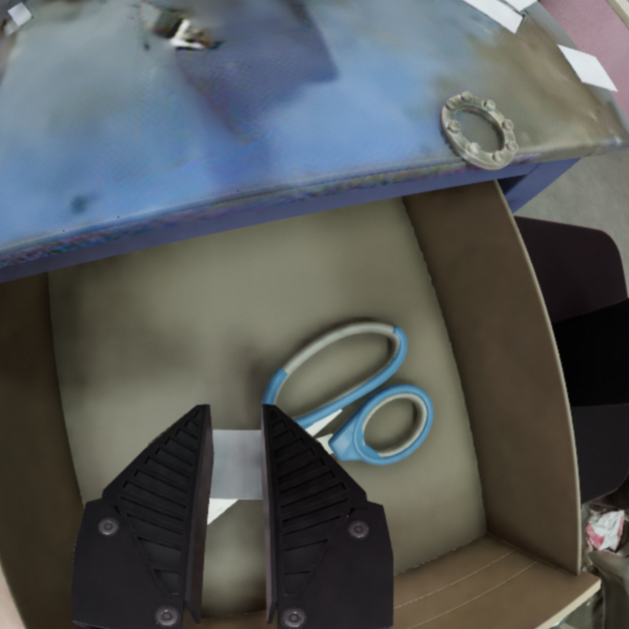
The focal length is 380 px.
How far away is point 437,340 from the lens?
0.682 feet

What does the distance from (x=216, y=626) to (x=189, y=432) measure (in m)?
0.142

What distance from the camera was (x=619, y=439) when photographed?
0.612m

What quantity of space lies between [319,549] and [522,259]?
125 millimetres

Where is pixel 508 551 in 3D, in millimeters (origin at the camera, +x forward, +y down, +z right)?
(165, 131, 110)

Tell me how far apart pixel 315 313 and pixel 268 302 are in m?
0.025

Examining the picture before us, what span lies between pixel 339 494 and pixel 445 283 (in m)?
0.140

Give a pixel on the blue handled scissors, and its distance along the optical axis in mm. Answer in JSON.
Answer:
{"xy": [322, 412], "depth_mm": 181}

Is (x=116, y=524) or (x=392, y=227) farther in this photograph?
(x=392, y=227)

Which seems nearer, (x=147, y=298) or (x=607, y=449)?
(x=147, y=298)

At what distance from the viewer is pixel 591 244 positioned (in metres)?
0.682

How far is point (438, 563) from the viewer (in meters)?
0.181

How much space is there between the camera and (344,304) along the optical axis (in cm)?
20.3

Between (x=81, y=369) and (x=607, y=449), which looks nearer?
(x=81, y=369)

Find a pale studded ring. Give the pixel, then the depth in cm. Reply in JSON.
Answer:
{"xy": [454, 136], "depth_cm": 7.6}

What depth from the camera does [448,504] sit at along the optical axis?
19.3cm

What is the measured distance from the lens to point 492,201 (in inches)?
5.70

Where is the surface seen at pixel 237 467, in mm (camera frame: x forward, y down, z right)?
(129, 56, -26)

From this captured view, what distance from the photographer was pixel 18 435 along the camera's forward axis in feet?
0.397
